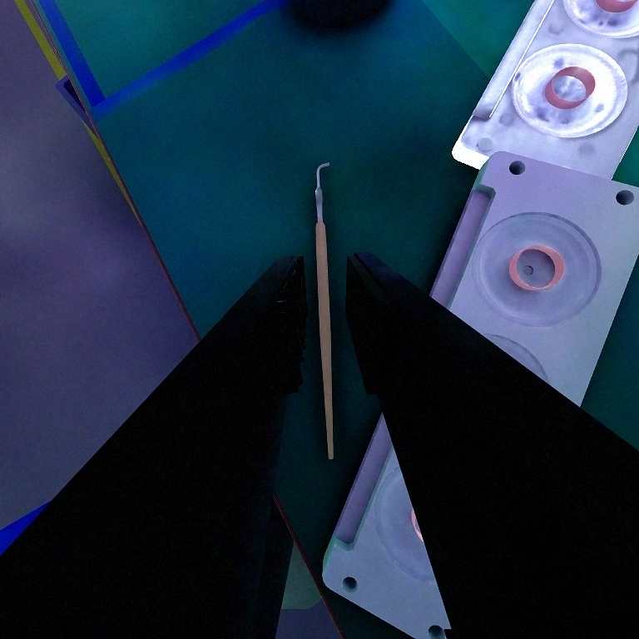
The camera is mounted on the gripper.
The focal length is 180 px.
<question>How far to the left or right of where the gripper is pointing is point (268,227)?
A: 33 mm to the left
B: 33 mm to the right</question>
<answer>A</answer>
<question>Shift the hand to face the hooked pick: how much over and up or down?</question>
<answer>0 mm to the left and 18 mm down</answer>
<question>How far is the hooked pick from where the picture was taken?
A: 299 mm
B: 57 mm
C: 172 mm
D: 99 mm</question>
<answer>D</answer>
